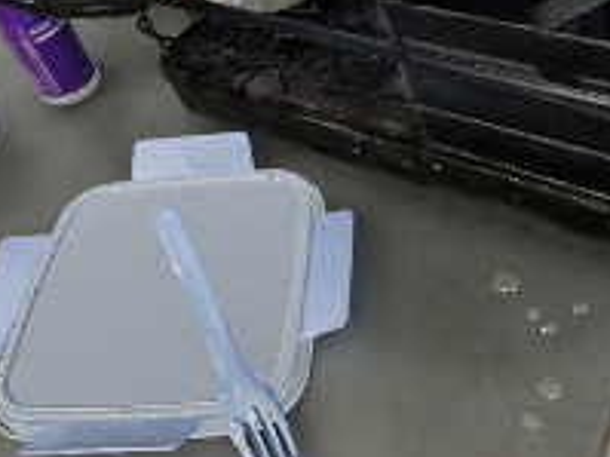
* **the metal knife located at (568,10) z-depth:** 0.234 meters
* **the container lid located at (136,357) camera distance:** 0.366 meters
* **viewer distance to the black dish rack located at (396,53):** 0.303 meters
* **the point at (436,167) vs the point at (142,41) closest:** the point at (436,167)
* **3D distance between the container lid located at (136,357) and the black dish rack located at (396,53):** 0.204 meters
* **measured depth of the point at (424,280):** 0.369 meters
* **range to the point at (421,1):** 0.326 meters
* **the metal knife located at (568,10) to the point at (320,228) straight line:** 0.193 meters
